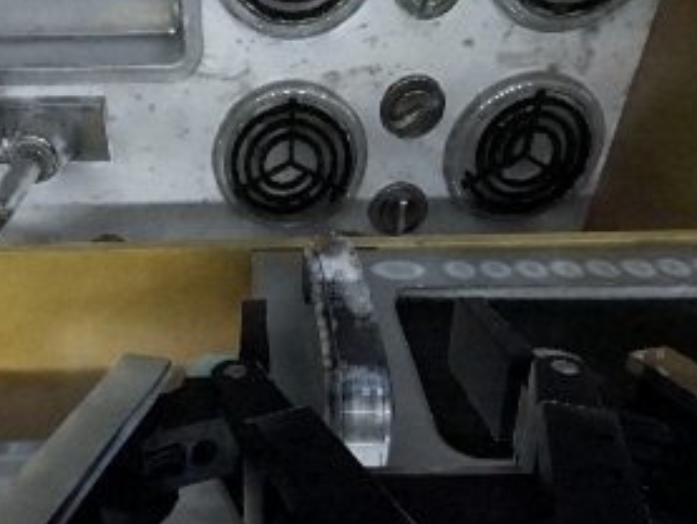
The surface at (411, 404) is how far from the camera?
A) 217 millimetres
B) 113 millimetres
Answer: A)
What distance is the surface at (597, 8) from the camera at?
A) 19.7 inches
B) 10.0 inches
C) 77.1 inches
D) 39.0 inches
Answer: A)
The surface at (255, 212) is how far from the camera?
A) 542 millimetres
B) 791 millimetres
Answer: A)
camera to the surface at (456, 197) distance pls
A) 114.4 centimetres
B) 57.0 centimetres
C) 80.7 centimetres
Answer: B)
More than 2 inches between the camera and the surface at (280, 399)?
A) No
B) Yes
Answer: B)
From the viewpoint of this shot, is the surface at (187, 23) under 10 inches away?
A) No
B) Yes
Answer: A)
